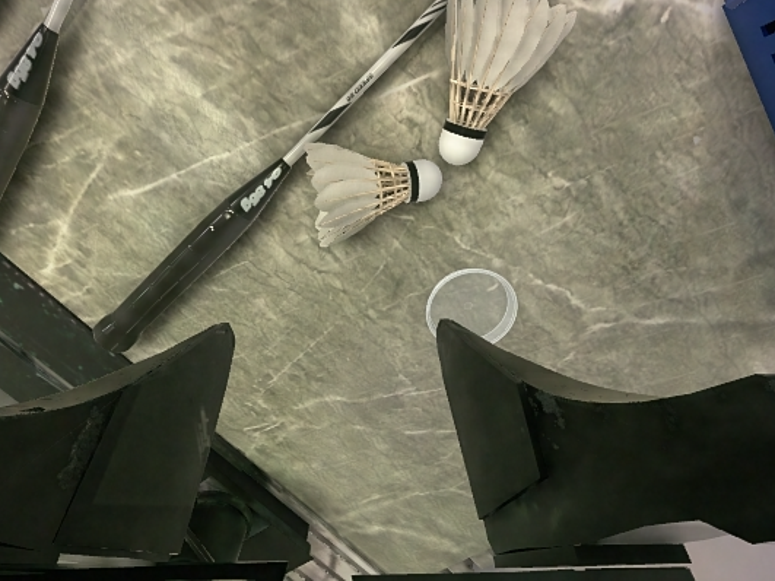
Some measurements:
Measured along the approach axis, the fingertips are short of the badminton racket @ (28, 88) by 16 cm.
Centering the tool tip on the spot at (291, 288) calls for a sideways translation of 4 cm left.
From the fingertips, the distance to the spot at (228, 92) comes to 19 cm.
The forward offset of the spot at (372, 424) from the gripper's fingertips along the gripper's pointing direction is 3 cm.
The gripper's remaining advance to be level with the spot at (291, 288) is 10 cm.
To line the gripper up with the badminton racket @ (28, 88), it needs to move 19 cm left.
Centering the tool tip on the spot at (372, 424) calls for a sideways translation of 3 cm right.
